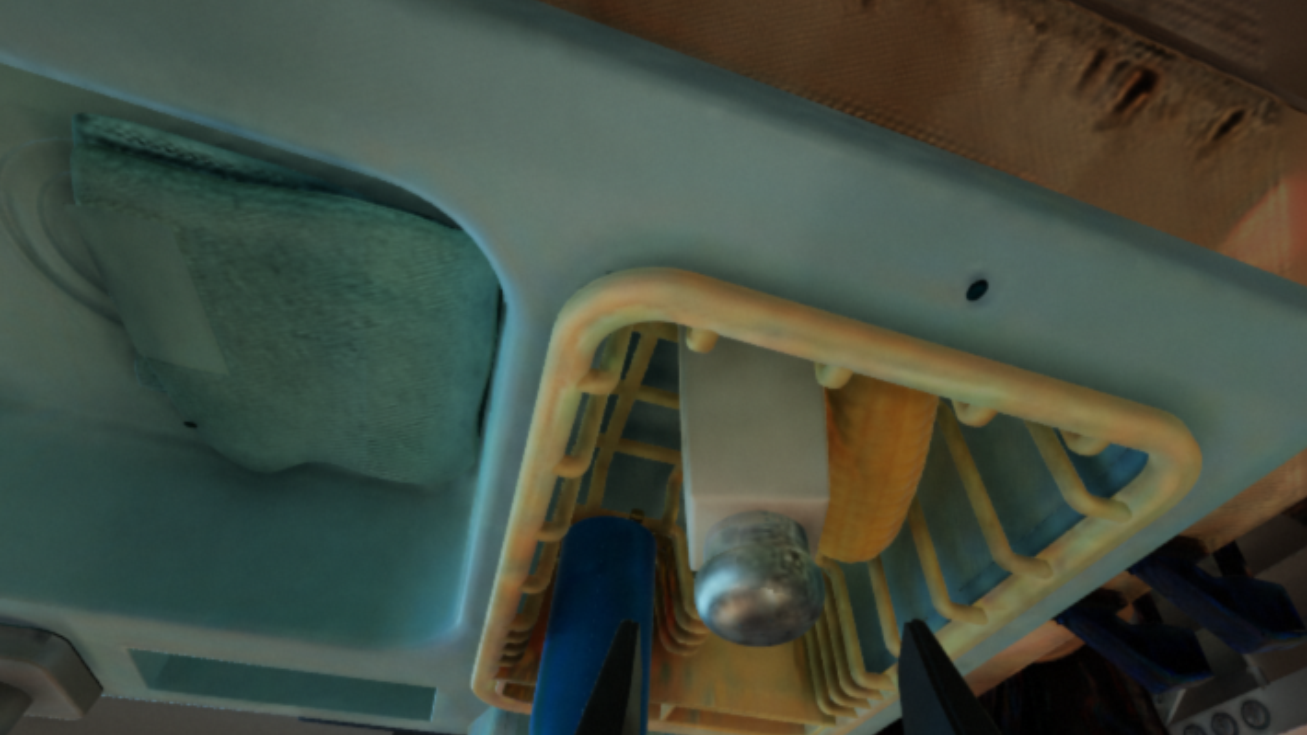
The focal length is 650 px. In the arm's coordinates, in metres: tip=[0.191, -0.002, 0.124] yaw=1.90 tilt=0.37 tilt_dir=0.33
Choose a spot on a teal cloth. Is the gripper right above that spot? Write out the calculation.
Teal cloth: at (317, 291)
Going straight down, the gripper lands at: (755, 445)
Gap right in the image ~ -0.109 m
Gap up in the image ~ 0.005 m
Image right, in the arm's axes = (cos(yaw), sin(yaw)) = (cos(1.90), sin(1.90)) = (-0.323, 0.946)
Image up, in the arm's axes = (-sin(yaw), cos(yaw)) = (-0.946, -0.323)
Move = gap right * image right + gap up * image up = -0.109 * (-0.323, 0.946) + 0.005 * (-0.946, -0.323) = (0.030, -0.105) m
Target = tip + move = (0.191, -0.002) + (0.030, -0.105) = (0.221, -0.107) m
Length of the move = sqrt(0.030**2 + (-0.105)**2) = 0.109 m
Lined up (within 0.02 m)? 0.109 >= 0.02, so no
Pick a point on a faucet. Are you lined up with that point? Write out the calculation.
Faucet: at (50, 660)
Going straight down, the gripper lands at: (755, 445)
Gap right in the image ~ -0.201 m
Gap up in the image ~ -0.089 m
Image right, in the arm's axes = (cos(yaw), sin(yaw)) = (cos(1.90), sin(1.90)) = (-0.323, 0.946)
Image up, in the arm's axes = (-sin(yaw), cos(yaw)) = (-0.946, -0.323)
Move = gap right * image right + gap up * image up = -0.201 * (-0.323, 0.946) + (-0.089) * (-0.946, -0.323) = (0.149, -0.161) m
Target = tip + move = (0.191, -0.002) + (0.149, -0.161) = (0.340, -0.163) m
Length of the move = sqrt(0.149**2 + (-0.161)**2) = 0.219 m
Lined up (within 0.02 m)? 0.219 >= 0.02, so no
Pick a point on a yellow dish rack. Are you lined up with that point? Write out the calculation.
Yellow dish rack: at (785, 682)
Going straight down, the gripper lands at: (755, 445)
Gap right in the image ~ 0.019 m
Gap up in the image ~ -0.130 m
Image right, in the arm's axes = (cos(yaw), sin(yaw)) = (cos(1.90), sin(1.90)) = (-0.323, 0.946)
Image up, in the arm's axes = (-sin(yaw), cos(yaw)) = (-0.946, -0.323)
Move = gap right * image right + gap up * image up = 0.019 * (-0.323, 0.946) + (-0.130) * (-0.946, -0.323) = (0.117, 0.060) m
Target = tip + move = (0.191, -0.002) + (0.117, 0.060) = (0.308, 0.058) m
Length of the move = sqrt(0.117**2 + 0.060**2) = 0.131 m
Lined up (within 0.02 m)? 0.131 >= 0.02, so no
